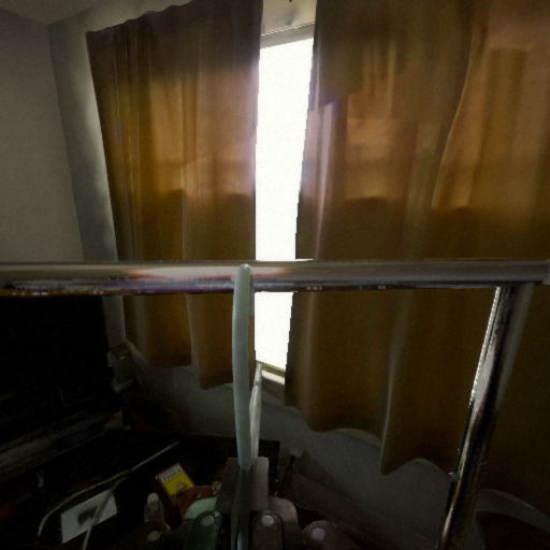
### Moving forward 7 centimetres along where it's aimed, does the hand stay short of the metal clothes rack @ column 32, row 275? Write 1 for yes and 0 for no.
0

### how far left right up down to get on the metal clothes rack
A rough figure will do. Say it as you would aloud.
fourteen centimetres left; ten centimetres up

